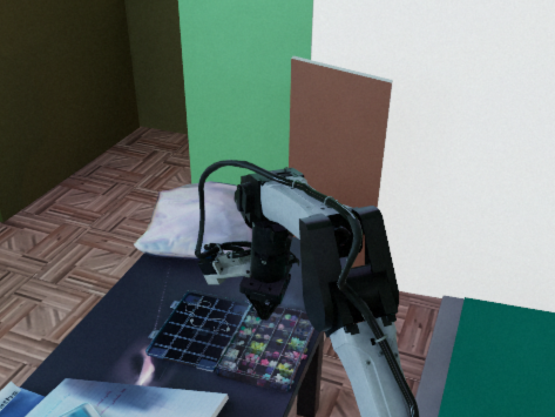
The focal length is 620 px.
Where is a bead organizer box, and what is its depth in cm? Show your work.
Pixel: (174, 341)
Endpoints: (166, 320), (307, 355)
Size in the image = sqrt((307 - 166)^2 + (355 - 320)^2) = 145 px
Real size: about 26.1 cm
Depth = focal length * real size / size in the image = 620 * 26.1 / 145 = 111.6 cm
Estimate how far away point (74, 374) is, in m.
0.995
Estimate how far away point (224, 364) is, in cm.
100.6
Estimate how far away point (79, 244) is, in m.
2.078
